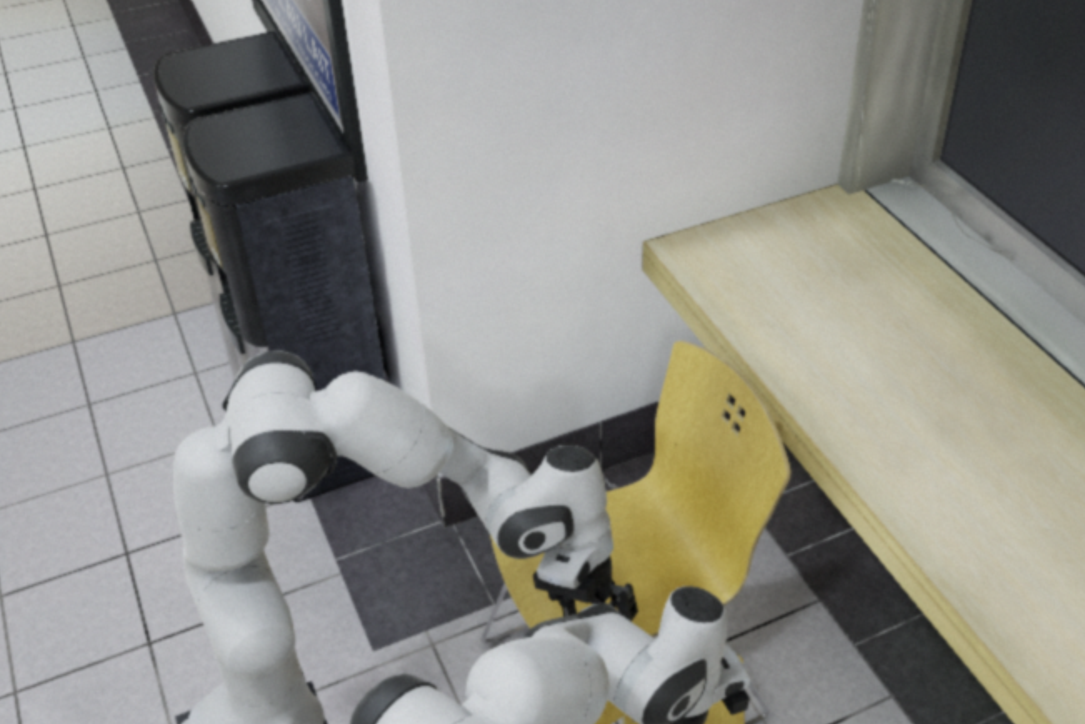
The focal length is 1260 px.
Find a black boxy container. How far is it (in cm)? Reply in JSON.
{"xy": [272, 189], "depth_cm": 272.8}
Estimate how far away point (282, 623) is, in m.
1.699
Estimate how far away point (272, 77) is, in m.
3.020
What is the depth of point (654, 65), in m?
2.695
